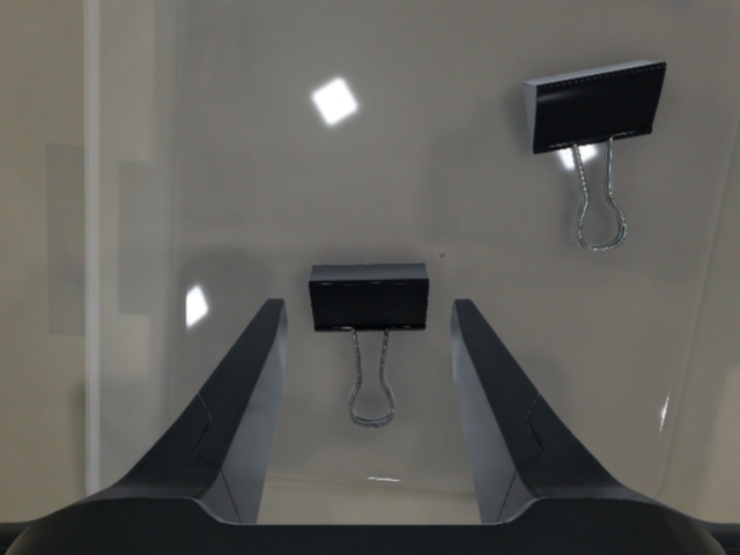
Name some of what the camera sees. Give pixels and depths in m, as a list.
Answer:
- large black binder clip [618, 88]: 0.145 m

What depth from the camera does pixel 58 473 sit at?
18.2 centimetres

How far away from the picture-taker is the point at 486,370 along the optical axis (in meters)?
0.120

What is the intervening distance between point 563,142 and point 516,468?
9.2 centimetres

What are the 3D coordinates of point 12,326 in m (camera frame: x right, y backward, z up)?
(-0.106, -0.172, -0.015)

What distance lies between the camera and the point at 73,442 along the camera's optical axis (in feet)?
0.589

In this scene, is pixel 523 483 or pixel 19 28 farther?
pixel 19 28

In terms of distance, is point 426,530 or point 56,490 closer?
point 426,530

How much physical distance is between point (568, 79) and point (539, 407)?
0.082 metres

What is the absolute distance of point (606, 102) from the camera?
147mm

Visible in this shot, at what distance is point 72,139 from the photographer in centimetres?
16.2

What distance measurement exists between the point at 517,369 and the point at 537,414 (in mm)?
12

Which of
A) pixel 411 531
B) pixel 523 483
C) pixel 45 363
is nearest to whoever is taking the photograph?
pixel 411 531

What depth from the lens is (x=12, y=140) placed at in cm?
16.2

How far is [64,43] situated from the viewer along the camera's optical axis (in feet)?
0.513

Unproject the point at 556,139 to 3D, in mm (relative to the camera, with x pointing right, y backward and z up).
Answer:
(50, -154, 37)

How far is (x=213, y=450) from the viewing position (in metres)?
0.103

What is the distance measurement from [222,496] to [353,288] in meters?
0.066
